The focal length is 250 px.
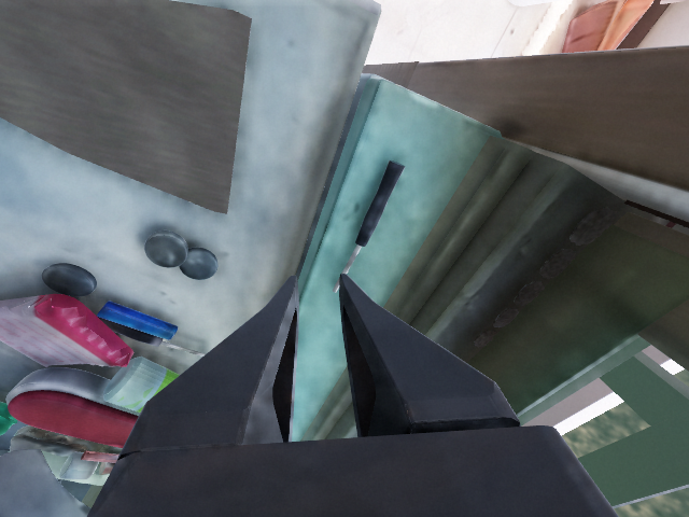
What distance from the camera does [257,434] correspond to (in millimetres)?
46

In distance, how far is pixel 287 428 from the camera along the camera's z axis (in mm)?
83

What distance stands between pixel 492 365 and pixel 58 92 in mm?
251

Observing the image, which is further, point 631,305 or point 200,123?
point 631,305

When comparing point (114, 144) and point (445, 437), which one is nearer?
point (445, 437)

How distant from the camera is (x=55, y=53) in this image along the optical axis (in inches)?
2.93

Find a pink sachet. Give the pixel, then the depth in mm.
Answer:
(42, 321), 118 mm

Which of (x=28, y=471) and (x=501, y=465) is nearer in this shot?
(x=501, y=465)

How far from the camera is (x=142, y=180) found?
0.102 metres

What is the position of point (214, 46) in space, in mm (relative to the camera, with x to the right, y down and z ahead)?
(-47, -75, 85)

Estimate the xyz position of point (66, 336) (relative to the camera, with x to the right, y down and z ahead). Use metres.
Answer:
(-0.156, 0.043, 0.127)

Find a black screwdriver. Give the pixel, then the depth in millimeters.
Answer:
(365, 233), 128 millimeters

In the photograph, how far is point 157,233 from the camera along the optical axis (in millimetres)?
122

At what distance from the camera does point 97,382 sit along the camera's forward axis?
163 millimetres

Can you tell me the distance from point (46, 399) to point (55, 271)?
0.096 metres

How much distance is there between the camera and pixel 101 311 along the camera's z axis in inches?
5.19

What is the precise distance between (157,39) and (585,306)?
0.215 meters

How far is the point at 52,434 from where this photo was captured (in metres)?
0.173
